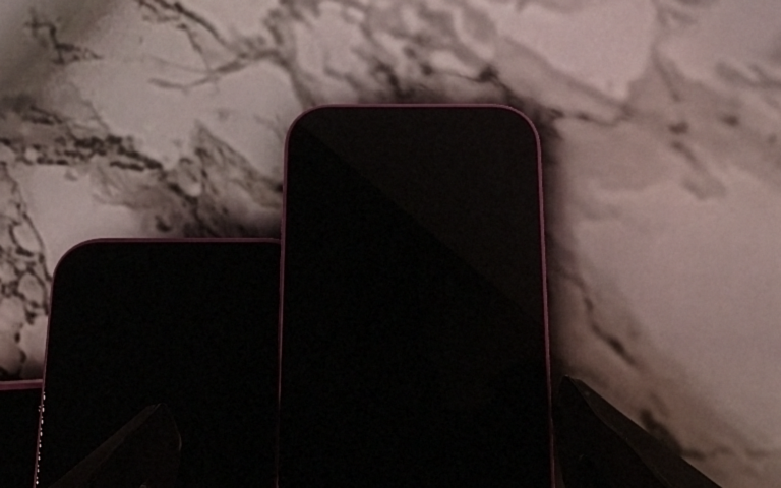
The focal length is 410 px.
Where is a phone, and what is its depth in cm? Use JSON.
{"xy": [388, 212], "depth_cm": 11.0}
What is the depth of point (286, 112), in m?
0.136
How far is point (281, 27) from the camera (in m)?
0.140
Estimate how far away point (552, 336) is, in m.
0.116
